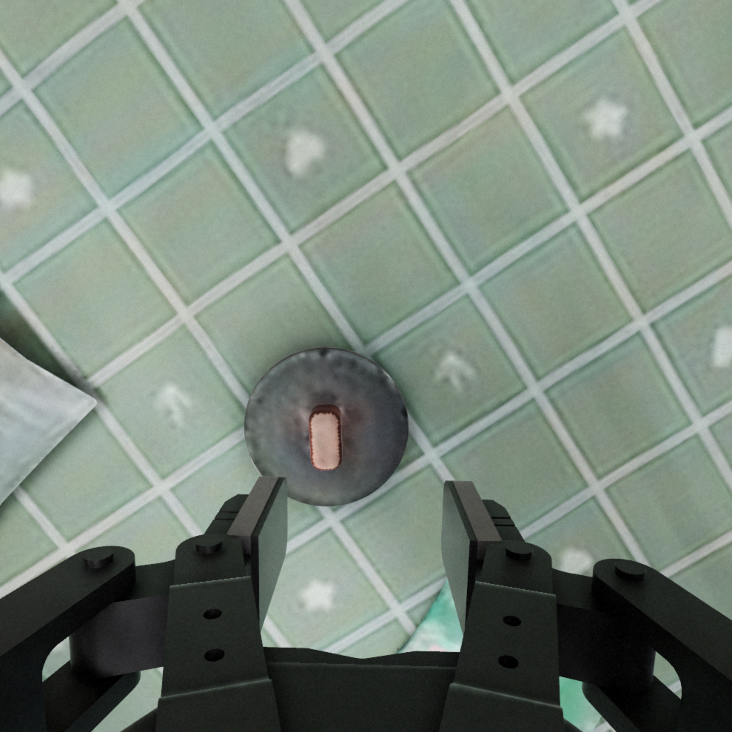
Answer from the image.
1. Estimate depth: point (544, 545). Answer in m. Answer in a sentence.
I'd say 0.246 meters.
2. i need the depth for the dark grey pot lid at (316, 435)
Answer in m. Tell me briefly.
0.206 meters, roughly.
3. Range to point (583, 54)? Answer in m. Tell me briefly.
Maybe 0.213 meters.
4. Depth estimate for point (519, 171), please. Answer in m. Tell me briefly.
0.220 meters.
5. Estimate the camera's range to point (641, 212). Answer in m. Tell me briefly.
Close to 0.223 meters.
6. At what distance from the camera does point (605, 297) appear? Answer in m. Tell me briefly.
Maybe 0.229 meters.
7. What's the depth to point (585, 411)? Answer in m. Answer in a sentence.
Point (585, 411) sits about 0.236 meters away.
